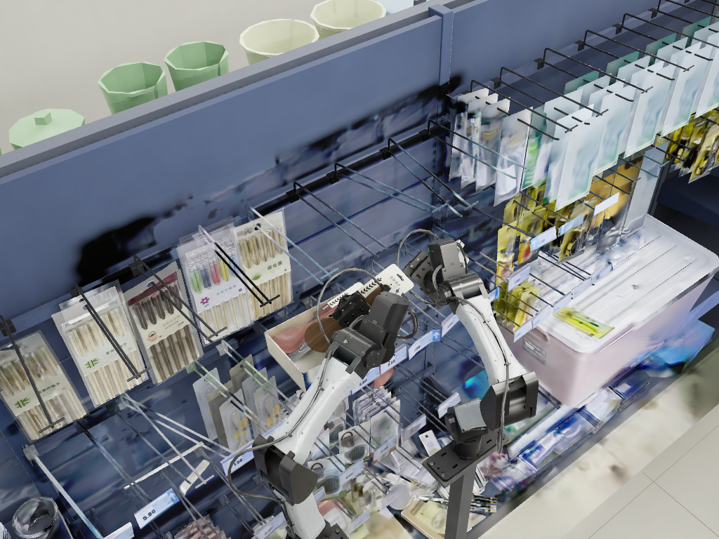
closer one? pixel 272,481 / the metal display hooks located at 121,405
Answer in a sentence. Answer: Pixel 272,481 is nearer.
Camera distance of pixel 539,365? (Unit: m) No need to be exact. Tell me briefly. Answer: Looks like 2.5 metres.
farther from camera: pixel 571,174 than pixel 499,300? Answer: No.
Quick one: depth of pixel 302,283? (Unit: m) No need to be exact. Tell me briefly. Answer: About 1.9 metres from the camera.
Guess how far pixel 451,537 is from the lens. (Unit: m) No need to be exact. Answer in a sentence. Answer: That's 2.0 metres.
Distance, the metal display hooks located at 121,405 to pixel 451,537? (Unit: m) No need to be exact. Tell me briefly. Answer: Approximately 1.0 metres.
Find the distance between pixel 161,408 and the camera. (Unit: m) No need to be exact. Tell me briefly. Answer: Roughly 1.8 metres.
